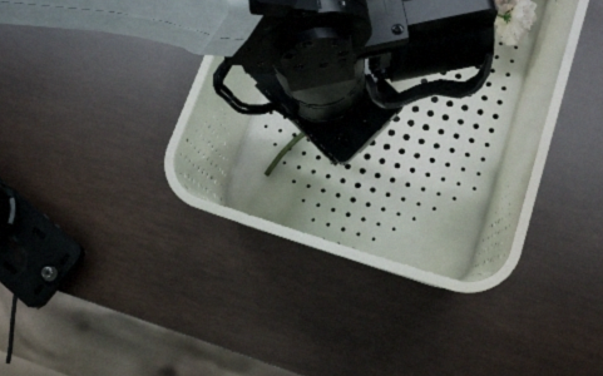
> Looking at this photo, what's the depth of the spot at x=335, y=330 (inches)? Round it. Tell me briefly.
I'd say 23 in.
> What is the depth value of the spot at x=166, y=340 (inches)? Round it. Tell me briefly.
It's roughly 53 in from the lens.
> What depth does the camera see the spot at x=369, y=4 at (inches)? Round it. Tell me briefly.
I'd say 14 in.
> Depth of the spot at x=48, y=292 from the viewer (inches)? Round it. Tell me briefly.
It's about 24 in away.
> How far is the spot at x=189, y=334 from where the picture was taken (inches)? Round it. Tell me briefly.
Roughly 24 in from the viewpoint.
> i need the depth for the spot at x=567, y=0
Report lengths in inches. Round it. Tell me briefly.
About 21 in from the camera.
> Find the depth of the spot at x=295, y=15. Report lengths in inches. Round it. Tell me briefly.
Approximately 12 in.
